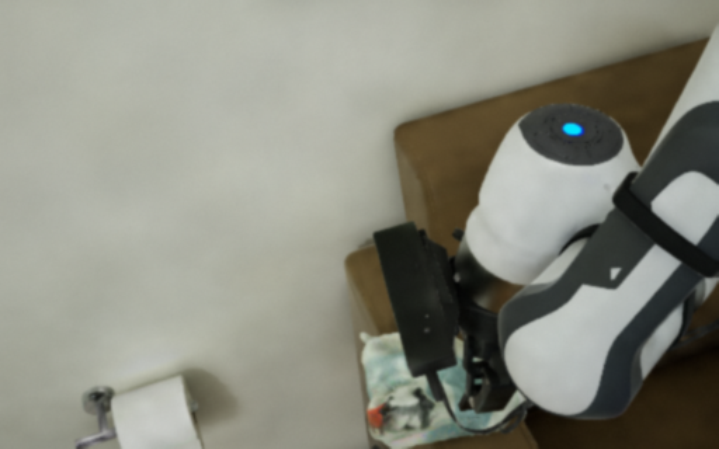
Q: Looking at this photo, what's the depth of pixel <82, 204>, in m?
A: Pixel <82, 204> sits 1.032 m from the camera.
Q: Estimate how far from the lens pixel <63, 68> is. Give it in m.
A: The estimated depth of pixel <63, 68> from the camera is 0.909 m.
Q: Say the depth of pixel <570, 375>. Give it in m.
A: The distance from the camera to pixel <570, 375> is 0.521 m.
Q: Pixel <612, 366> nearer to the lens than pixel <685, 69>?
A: Yes
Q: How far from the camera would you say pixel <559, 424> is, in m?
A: Looking through the camera, pixel <559, 424> is about 1.219 m away.
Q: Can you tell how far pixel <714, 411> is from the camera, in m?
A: The z-distance from the camera to pixel <714, 411> is 1.204 m.
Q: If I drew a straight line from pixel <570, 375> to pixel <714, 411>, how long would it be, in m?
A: Going straight from pixel <570, 375> to pixel <714, 411> covers 0.799 m.
